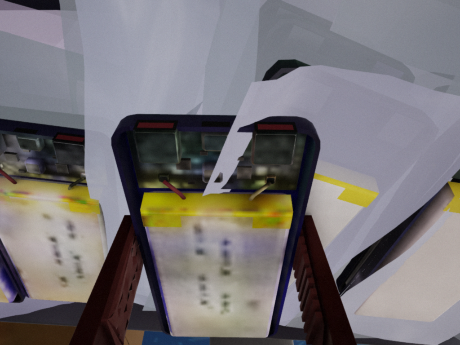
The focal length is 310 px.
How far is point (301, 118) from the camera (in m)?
0.10
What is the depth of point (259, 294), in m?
0.14
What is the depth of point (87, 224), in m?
0.16
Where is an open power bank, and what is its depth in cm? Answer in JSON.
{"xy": [241, 276], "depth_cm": 13.6}
